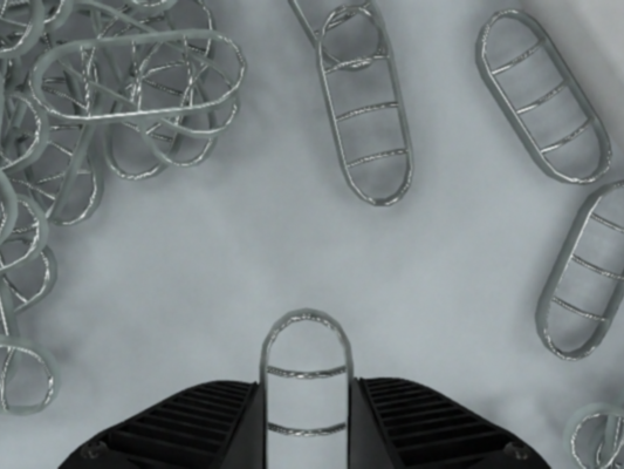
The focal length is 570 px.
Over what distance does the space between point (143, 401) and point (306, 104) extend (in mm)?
100

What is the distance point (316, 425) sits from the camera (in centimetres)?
17.1

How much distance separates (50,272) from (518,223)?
0.443 feet

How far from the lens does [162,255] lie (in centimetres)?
16.7

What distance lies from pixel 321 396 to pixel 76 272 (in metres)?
0.081

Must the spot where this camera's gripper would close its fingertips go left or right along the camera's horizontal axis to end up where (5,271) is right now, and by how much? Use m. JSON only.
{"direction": "left", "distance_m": 0.081}

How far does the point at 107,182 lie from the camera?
6.53 inches

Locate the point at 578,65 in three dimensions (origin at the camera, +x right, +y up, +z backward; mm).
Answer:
(74, 47, -158)

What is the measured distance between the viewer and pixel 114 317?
16.9cm

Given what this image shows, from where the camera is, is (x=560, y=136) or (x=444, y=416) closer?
(x=444, y=416)

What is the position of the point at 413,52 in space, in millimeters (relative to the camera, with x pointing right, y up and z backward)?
(29, 52, -164)

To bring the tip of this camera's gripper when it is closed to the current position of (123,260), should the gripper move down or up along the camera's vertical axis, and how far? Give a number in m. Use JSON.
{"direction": "up", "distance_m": 0.036}

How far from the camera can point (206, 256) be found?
168 millimetres

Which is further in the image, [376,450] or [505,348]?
[505,348]

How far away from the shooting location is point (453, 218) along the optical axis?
6.58 inches

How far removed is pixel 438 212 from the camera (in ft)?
0.548

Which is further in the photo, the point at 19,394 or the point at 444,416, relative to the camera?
the point at 19,394

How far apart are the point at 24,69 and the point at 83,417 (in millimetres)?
103

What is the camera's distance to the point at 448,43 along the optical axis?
0.163 m

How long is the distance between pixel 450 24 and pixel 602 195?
0.213 ft

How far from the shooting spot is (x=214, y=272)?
16.8 centimetres

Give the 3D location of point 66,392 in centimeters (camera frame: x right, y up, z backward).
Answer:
(-7.3, -4.7, -17.0)

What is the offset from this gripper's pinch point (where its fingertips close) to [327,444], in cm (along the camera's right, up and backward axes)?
(0.6, -2.0, -4.4)

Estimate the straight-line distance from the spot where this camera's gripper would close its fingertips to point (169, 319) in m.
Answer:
0.061

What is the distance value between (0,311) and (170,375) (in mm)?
50
